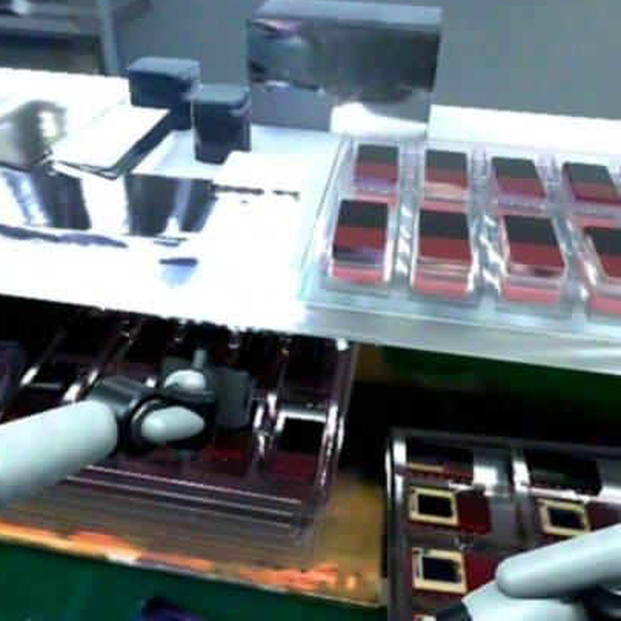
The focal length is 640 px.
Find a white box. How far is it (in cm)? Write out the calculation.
Position in the image: (275, 182)
Edge pixels: (216, 175), (310, 183)
Size in the image = sqrt((310 - 216)**2 + (183 - 175)**2) = 94 px
Physical size ~ 11.2 cm
Distance from the camera = focal length * physical size / size in the image = 640 * 11.2 / 94 = 76.3 cm
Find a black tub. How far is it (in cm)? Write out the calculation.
Position in the image: (220, 122)
Edge pixels: (192, 124), (250, 122)
Size in the image = sqrt((250 - 192)**2 + (124 - 122)**2) = 58 px
Physical size ~ 7.8 cm
Distance from the camera = focal length * physical size / size in the image = 640 * 7.8 / 58 = 86.1 cm
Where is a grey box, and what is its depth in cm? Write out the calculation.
Position in the image: (388, 51)
Edge pixels: (246, 60), (436, 73)
Size in the image = sqrt((436 - 246)**2 + (73 - 60)**2) = 190 px
Physical size ~ 27.3 cm
Distance from the camera = focal length * physical size / size in the image = 640 * 27.3 / 190 = 92.0 cm
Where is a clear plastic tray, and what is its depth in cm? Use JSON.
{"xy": [575, 214], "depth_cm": 68.0}
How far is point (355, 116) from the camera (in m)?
0.945
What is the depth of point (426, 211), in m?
0.672
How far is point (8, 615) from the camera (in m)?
0.785
